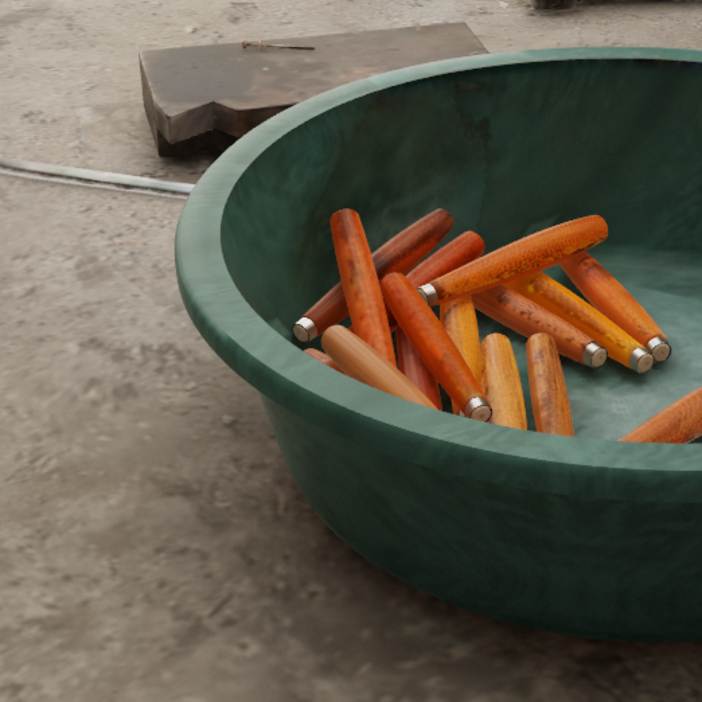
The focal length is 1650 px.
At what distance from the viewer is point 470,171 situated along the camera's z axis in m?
1.347

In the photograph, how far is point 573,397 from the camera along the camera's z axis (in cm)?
119.1

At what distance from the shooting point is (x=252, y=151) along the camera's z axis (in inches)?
47.09

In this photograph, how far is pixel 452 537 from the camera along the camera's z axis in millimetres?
954

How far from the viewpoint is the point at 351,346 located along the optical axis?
1150 mm

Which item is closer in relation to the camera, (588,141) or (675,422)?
(675,422)

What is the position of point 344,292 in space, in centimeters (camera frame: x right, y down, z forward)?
(-0.4, -4.3, 122.5)

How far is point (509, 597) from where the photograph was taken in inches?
38.24

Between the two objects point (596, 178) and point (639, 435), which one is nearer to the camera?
point (639, 435)

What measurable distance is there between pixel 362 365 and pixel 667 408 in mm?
213

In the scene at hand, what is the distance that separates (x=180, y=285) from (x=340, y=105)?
0.948 ft

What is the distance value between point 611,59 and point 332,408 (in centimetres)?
55.0

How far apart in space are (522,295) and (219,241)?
31.3cm

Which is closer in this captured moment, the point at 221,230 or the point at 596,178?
the point at 221,230

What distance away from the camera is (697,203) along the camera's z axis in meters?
1.351

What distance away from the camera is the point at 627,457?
848 mm

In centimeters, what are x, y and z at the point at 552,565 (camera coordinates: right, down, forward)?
(11.5, 12.3, 93.5)

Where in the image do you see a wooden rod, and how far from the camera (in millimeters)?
(428, 230), 1296 millimeters
